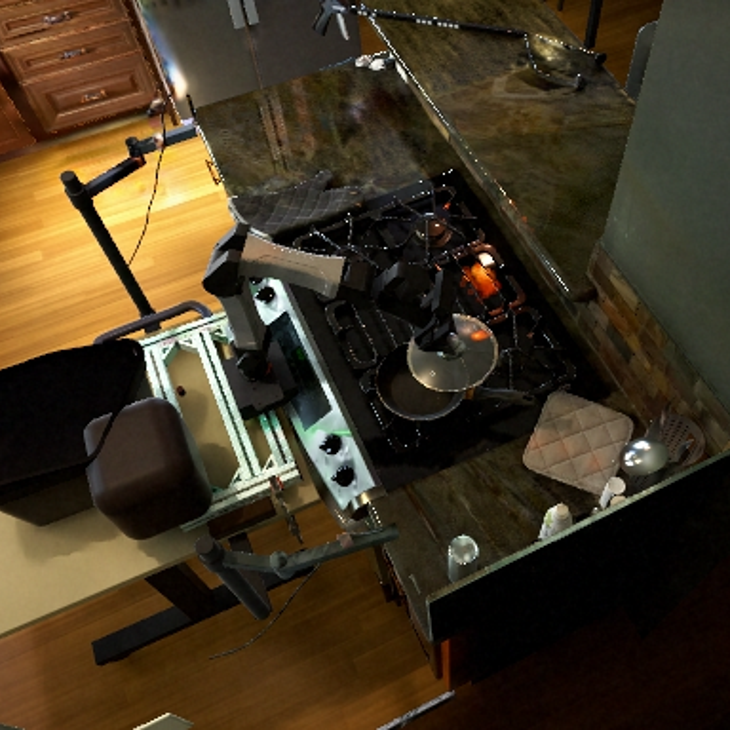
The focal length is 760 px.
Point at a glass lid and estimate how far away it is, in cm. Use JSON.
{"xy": [470, 373], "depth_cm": 156.1}
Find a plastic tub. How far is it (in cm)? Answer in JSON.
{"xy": [75, 493], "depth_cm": 159.5}
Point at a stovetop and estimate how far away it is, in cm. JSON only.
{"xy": [519, 295], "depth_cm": 184.3}
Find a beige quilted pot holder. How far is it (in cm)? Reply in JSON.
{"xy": [565, 455], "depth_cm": 164.7}
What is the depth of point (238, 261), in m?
1.337
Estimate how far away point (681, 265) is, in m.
1.355
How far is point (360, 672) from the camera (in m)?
2.280
